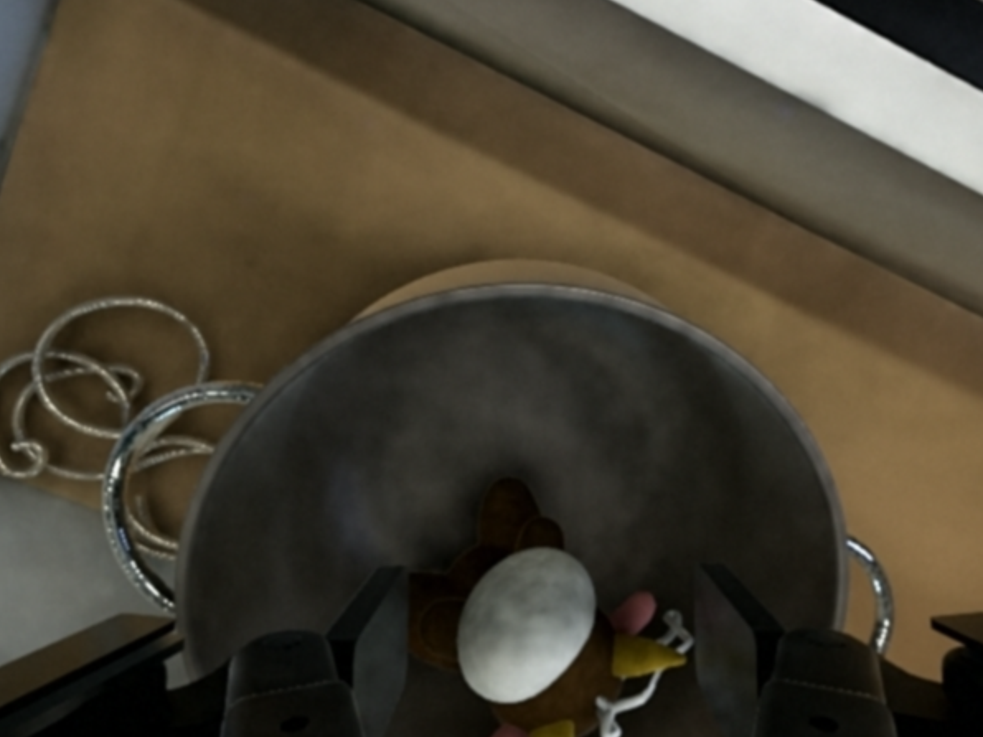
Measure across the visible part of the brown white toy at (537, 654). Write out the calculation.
True size ≈ 5.0 cm
Edge pixels: (440, 572), (615, 721)
Size in pixels = √((615 − 440)² + (721 − 572)²) = 230 px
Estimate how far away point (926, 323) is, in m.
0.174
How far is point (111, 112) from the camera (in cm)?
15.2
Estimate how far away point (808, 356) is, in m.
0.175
